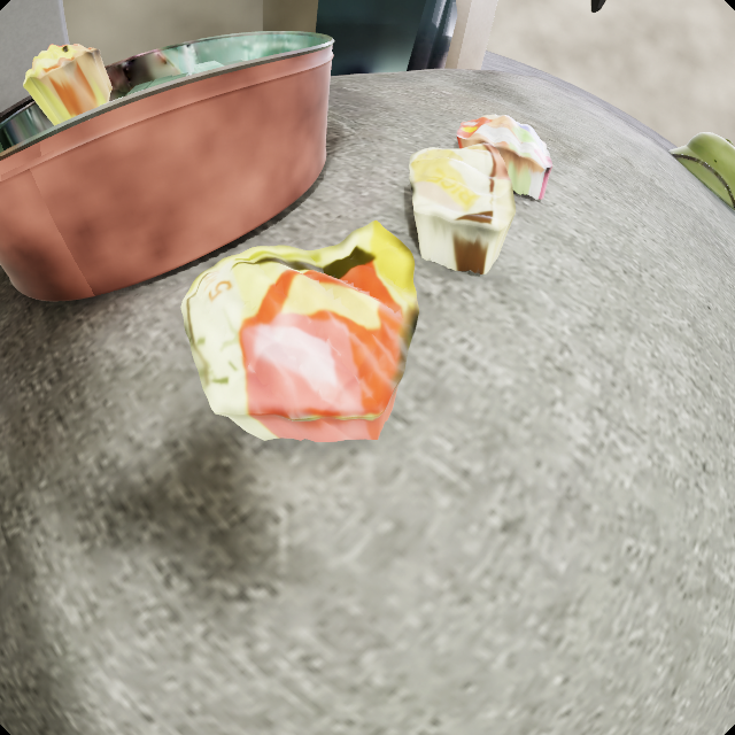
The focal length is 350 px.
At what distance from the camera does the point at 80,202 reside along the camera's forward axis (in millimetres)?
85

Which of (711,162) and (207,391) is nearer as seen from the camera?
(207,391)

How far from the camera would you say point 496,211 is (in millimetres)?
124

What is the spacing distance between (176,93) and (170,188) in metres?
0.04

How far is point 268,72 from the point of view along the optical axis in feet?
0.31

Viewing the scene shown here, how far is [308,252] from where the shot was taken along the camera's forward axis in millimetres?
93

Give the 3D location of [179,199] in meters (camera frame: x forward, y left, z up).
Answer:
(0.109, 0.070, 0.063)

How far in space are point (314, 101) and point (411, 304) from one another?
0.411 ft

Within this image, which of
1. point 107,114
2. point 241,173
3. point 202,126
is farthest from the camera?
point 241,173

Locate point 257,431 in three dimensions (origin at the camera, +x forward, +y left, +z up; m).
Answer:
(0.087, 0.028, -0.016)

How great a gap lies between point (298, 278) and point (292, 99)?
100 millimetres

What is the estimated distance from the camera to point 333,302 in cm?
7.6

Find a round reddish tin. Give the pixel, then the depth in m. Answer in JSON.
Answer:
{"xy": [233, 136], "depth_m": 0.105}

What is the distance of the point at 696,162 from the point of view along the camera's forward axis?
0.44 meters

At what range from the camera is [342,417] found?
7.6 centimetres

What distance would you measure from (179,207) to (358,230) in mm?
75

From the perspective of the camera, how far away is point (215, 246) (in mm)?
136

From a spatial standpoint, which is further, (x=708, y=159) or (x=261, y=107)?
(x=708, y=159)
